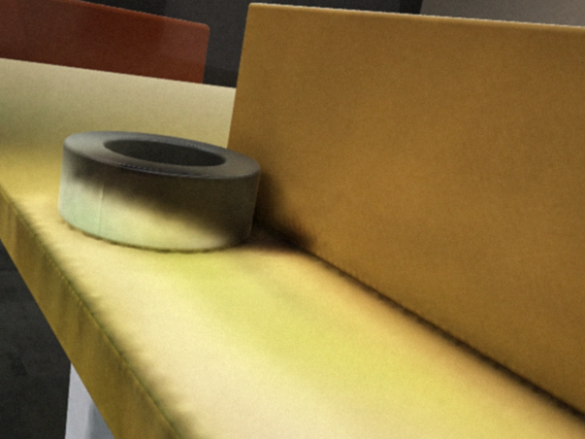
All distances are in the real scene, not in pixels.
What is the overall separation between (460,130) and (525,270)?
0.030m

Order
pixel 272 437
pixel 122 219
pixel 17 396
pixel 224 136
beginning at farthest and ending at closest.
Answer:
pixel 17 396
pixel 224 136
pixel 122 219
pixel 272 437

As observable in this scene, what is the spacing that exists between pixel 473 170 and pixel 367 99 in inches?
1.36

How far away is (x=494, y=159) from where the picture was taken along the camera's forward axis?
0.378 ft

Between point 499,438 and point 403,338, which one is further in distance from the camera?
point 403,338

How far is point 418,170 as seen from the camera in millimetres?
130

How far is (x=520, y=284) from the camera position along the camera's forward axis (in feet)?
0.365

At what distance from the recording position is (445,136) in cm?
12.4

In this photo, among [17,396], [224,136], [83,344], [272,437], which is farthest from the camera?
[17,396]

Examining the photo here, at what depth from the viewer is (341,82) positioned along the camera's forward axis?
0.489 ft

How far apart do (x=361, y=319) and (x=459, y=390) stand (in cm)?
2.7

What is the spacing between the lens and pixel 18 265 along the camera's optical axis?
5.93 inches

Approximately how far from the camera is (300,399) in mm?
93

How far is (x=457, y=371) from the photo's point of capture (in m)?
0.112

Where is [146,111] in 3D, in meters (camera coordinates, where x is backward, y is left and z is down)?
(-0.377, 0.092, -0.068)

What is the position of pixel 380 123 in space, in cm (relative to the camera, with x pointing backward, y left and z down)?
(-13.9, -2.0, -2.2)

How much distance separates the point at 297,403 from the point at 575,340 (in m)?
0.049

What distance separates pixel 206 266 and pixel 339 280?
0.106 ft

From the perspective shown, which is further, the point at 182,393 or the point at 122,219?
the point at 122,219

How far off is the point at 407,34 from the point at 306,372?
0.076 metres

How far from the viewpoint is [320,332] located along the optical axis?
0.117 meters

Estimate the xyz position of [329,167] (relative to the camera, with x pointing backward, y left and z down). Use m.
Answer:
(-0.153, -0.009, -0.013)

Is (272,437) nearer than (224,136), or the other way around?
(272,437)
